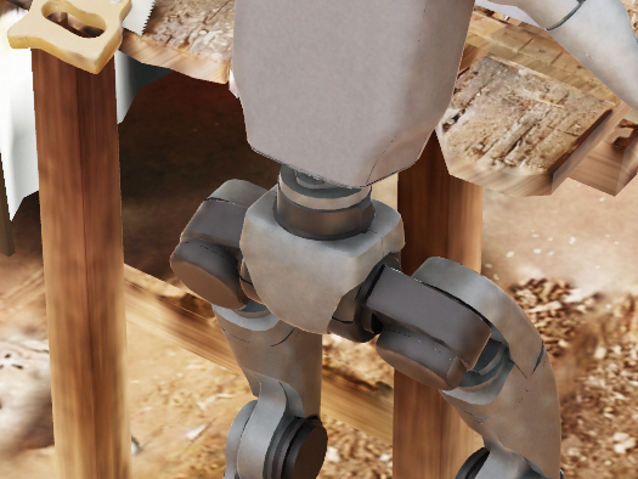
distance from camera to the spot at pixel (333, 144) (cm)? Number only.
333
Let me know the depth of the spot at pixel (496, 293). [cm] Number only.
345
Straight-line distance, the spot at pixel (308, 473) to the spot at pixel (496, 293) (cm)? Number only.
42
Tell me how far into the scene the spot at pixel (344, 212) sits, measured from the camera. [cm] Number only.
340
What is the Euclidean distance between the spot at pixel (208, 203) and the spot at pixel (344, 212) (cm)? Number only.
20
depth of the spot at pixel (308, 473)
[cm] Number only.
379
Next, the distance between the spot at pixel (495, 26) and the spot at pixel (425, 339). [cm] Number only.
36
